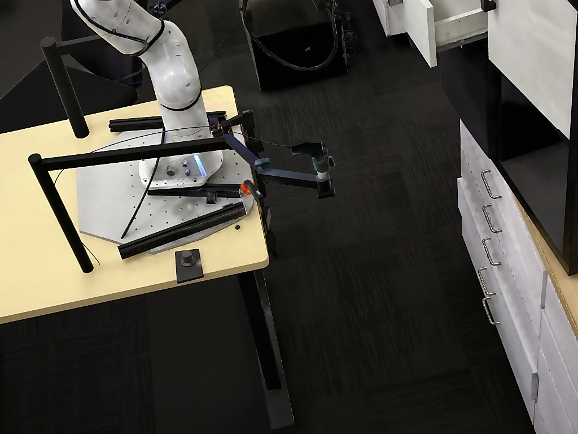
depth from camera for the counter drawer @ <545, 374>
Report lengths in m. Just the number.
2.63
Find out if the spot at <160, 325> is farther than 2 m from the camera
yes
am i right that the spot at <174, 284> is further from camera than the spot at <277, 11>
no
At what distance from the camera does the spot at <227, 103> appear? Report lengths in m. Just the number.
2.92
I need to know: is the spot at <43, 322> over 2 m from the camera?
yes
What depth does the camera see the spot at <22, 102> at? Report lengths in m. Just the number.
3.69
